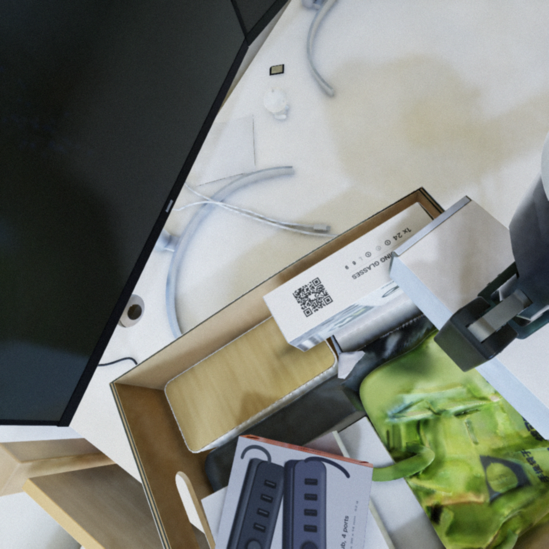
Tell me the distance from the viewpoint to the wood-grain slab at <206, 418>.
473 millimetres
At what distance from the camera does the cable at <314, 226> appear?
709 millimetres
I'm trying to figure out how much farther back the surface at <143, 277> is than the surface at <402, 346>. Any idea?
288 millimetres
So how far away from us is the surface at <532, 497> in this picture?
348 millimetres
I need to know if the surface at <486, 184> is closer than 1000 millimetres to the camera.
Yes
Find the depth of the surface at <42, 541>.
974 millimetres
How far into the scene is the surface at <476, 49>, counting from the camera?
765 millimetres
